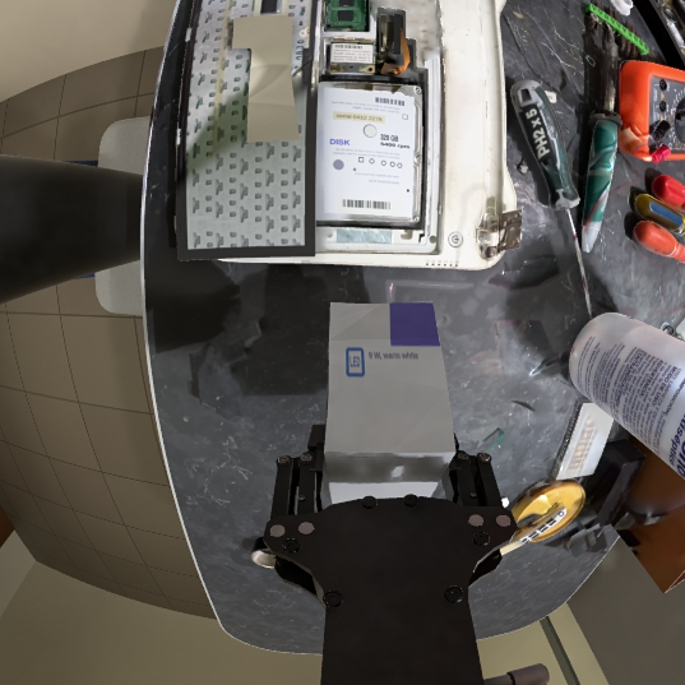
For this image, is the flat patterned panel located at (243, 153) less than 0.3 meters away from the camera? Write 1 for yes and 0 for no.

1

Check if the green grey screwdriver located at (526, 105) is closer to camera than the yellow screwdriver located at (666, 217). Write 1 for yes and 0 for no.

1

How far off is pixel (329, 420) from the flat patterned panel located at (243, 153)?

approx 0.168 meters

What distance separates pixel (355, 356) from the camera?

About 0.167 meters.

